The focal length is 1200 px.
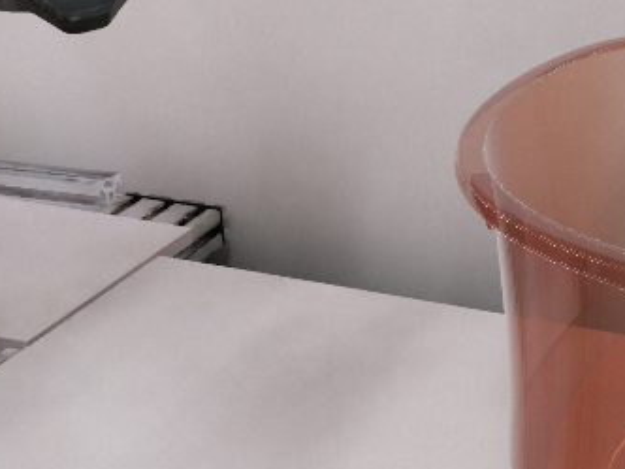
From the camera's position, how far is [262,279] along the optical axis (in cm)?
78.2

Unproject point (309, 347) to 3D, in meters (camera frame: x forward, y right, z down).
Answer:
(0.694, -0.002, 0.065)

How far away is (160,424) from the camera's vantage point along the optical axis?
625 millimetres

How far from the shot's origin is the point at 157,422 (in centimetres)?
62.7

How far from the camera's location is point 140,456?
1.962 feet

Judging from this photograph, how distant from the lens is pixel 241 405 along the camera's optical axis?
2.094 feet

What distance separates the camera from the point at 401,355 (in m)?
0.681

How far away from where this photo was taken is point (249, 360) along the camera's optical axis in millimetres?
683

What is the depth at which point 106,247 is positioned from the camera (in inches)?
32.82

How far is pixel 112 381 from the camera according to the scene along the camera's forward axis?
2.194ft

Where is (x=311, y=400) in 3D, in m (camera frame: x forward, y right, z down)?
(0.640, -0.001, 0.087)

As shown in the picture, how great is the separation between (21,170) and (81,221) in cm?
11.3

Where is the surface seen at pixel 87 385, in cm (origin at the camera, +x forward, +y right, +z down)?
(66.6, -12.5, 8.3)
